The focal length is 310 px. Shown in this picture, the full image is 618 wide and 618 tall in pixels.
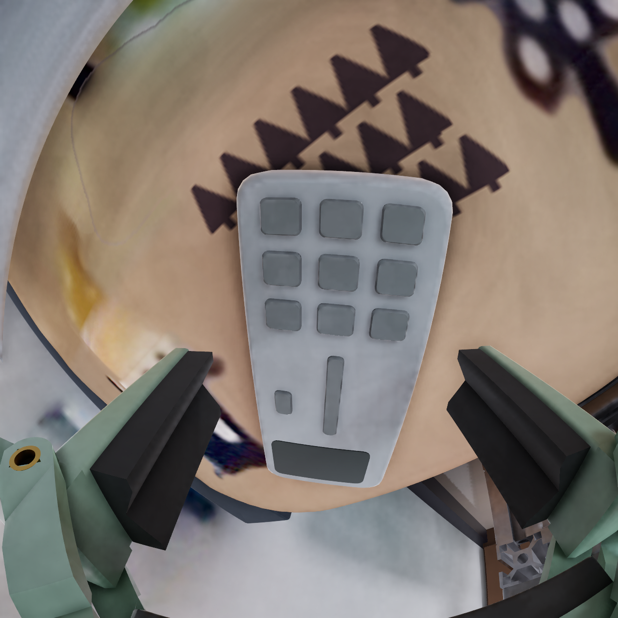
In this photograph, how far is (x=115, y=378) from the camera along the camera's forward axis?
6.82 inches

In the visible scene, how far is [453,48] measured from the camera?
0.206ft

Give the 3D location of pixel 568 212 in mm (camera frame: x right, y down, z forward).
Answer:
(102, -38, 85)

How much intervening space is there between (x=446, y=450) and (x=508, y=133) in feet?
0.507

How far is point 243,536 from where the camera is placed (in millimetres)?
248

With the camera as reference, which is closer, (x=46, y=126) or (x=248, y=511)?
(x=46, y=126)

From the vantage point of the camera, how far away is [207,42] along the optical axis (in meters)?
0.075

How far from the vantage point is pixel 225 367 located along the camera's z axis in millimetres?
141

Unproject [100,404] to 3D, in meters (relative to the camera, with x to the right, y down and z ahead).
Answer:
(-0.177, 0.081, 0.208)

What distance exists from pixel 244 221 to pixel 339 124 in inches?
1.82

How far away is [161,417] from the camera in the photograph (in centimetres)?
5.1

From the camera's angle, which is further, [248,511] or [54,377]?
[248,511]

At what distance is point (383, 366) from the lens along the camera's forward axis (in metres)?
0.102

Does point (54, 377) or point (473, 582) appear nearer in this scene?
point (54, 377)

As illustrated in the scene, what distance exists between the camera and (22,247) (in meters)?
0.138

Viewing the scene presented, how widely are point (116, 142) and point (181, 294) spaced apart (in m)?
0.075

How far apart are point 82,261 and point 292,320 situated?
0.386ft

